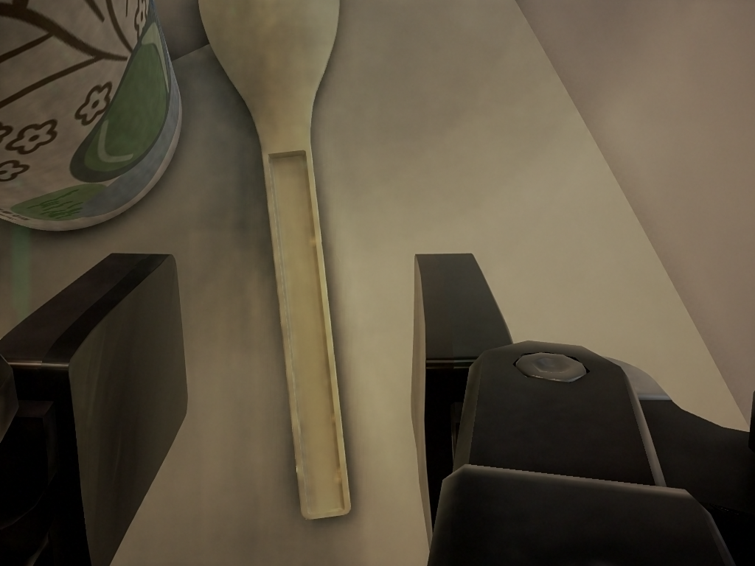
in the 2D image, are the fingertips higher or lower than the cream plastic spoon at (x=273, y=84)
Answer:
Lower.
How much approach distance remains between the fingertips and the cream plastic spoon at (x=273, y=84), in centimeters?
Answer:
10.8 cm.
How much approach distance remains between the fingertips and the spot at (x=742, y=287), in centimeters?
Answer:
9.5 cm.
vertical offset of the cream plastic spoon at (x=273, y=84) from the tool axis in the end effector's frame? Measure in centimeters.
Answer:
2.4 cm up.
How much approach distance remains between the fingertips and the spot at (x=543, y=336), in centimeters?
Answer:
8.7 cm.
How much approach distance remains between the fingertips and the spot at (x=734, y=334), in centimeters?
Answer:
9.0 cm.
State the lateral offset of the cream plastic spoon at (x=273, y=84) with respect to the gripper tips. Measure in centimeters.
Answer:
1.6 cm left.
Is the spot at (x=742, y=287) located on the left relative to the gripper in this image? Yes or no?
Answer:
No.
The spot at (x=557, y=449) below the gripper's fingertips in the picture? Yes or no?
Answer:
Yes.
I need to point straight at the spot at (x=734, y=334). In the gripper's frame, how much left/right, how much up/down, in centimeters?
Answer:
9.7 cm right, then 3.5 cm down.
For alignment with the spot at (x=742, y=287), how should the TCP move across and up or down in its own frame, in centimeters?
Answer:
10.0 cm right, then 2.4 cm down.
